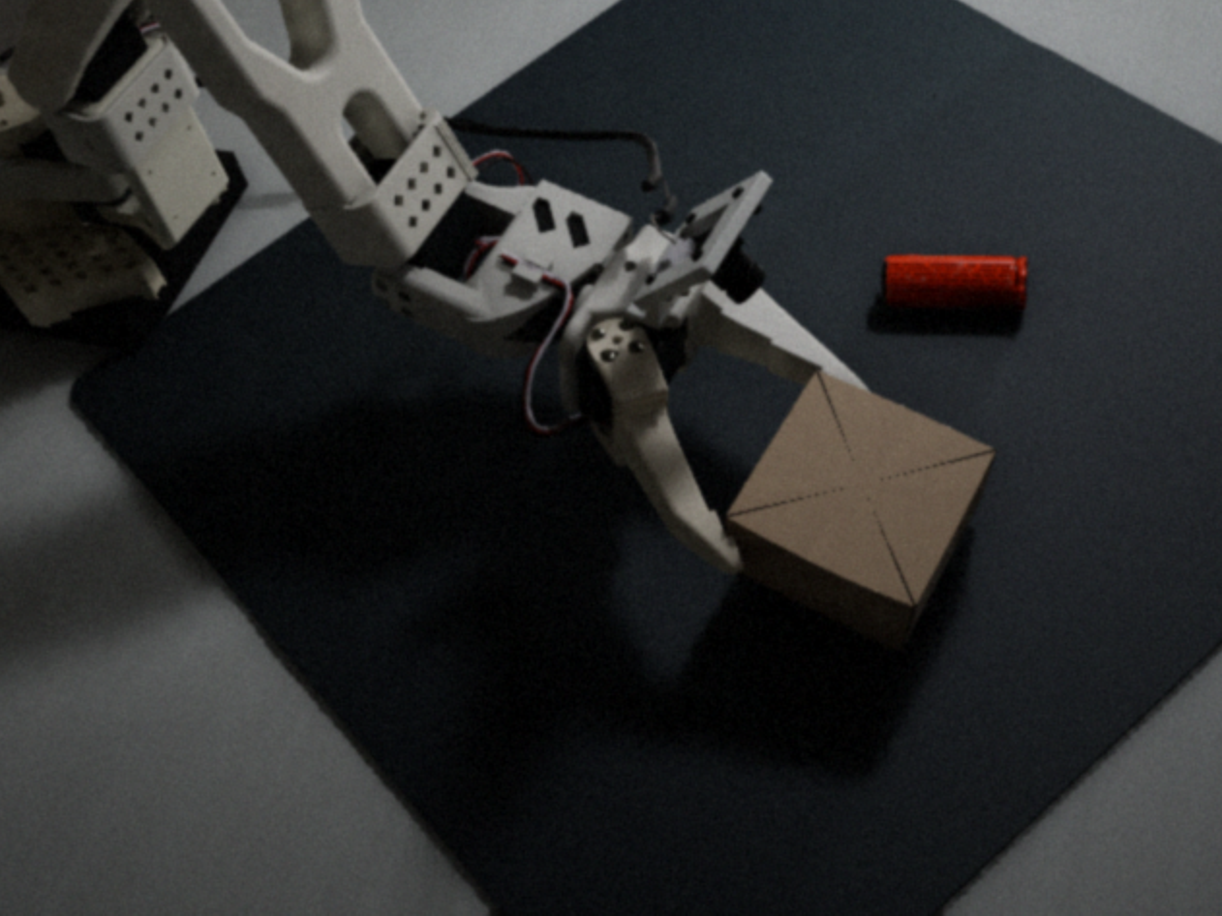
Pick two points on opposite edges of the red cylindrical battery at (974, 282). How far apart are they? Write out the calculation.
Real span ≈ 5.2 cm
Opposite edges: (881, 282), (1026, 282)
Apparent span = 1026 - 881 = 145 px
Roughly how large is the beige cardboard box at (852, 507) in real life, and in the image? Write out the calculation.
Real span ≈ 7.3 cm
Opposite edges: (803, 606), (903, 407)
Apparent span = sqrt((903 - 803)^2 + (606 - 407)^2) = 223 px
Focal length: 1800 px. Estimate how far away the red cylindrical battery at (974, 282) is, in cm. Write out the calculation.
Depth = focal length * real span / apparent span = 1800 * 5.2 / 145 = 64.6 cm
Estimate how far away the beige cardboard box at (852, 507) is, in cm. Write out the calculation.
Depth = focal length * real span / apparent span = 1800 * 7.3 / 223 = 58.9 cm
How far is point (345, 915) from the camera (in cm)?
56.7
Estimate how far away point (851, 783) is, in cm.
55.8
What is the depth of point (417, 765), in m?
0.593
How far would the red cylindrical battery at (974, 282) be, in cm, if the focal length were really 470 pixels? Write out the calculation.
Depth = focal length * real span / apparent span = 470 * 5.2 / 145 = 16.9 cm
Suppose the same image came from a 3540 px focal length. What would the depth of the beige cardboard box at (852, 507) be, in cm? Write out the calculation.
Depth = focal length * real span / apparent span = 3540 * 7.3 / 223 = 115.9 cm
